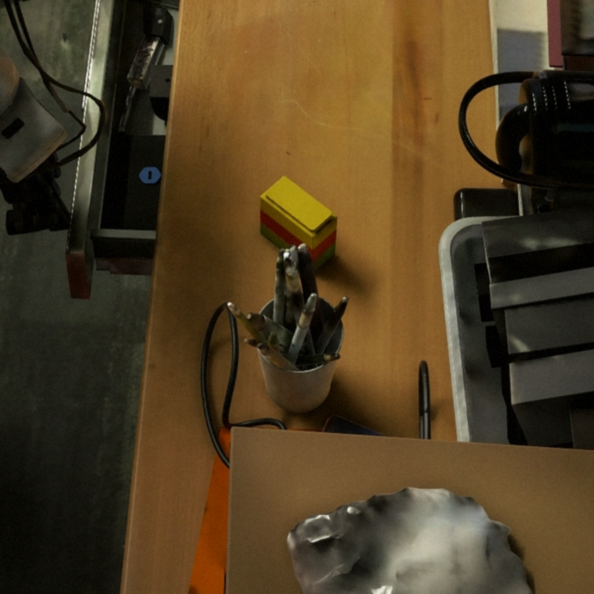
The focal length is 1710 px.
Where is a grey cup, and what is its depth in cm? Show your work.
Location: (305, 394)
Edge pixels: (264, 378), (330, 388)
Span in the image = sqrt((330 - 264)**2 + (388 - 378)**2) = 67 px
Actual span ~ 5.9 cm
Depth = focal length * actual span / span in the image = 1710 * 5.9 / 67 = 150.6 cm
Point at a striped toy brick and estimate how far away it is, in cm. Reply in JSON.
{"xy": [289, 237], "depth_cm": 151.5}
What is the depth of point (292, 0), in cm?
170.7
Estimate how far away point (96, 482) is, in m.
2.455
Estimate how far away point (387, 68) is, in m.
1.662
